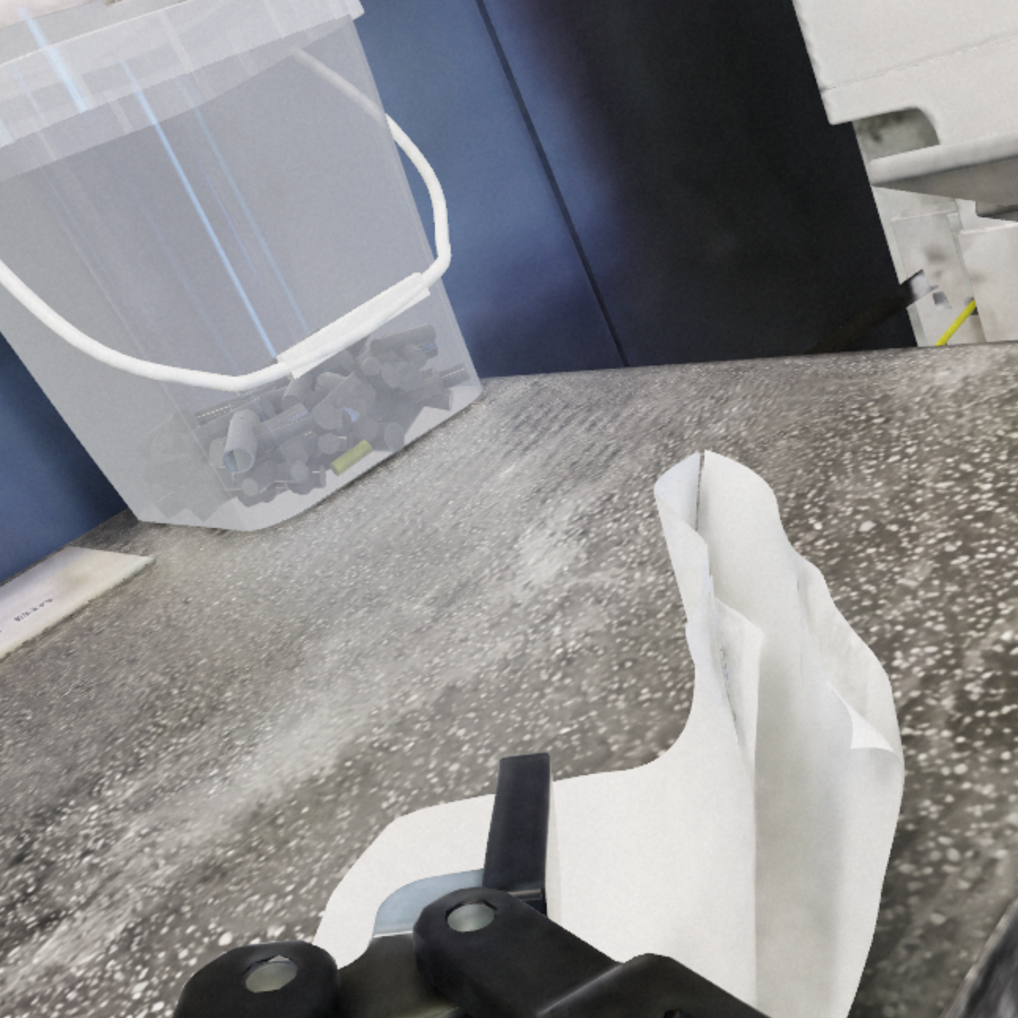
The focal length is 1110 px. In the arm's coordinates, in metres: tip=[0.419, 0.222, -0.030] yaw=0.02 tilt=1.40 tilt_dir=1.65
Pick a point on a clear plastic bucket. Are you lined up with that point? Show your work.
Clear plastic bucket: pixel (260, 268)
Spot straight below the gripper: (901, 957)
Error right in the picture ≈ -0.157 m
Error up in the picture ≈ 0.370 m
Picture right, in the arm's axes = (cos(yaw), sin(yaw)) = (cos(0.02), sin(0.02)) = (1.000, 0.020)
Picture up, in the arm's axes = (-sin(yaw), cos(yaw)) = (-0.020, 1.000)
Move = error right × picture right + error up × picture up = -0.157 × (1.000, 0.020) + 0.370 × (-0.020, 1.000) = (-0.164, 0.367) m
Target = tip + move = (0.419, 0.222) + (-0.164, 0.367) = (0.255, 0.589) m
Distance to move = √((-0.164)² + 0.367²) = 0.402 m
Lined up (within 0.02 m)? 0.402 ≥ 0.02, so no
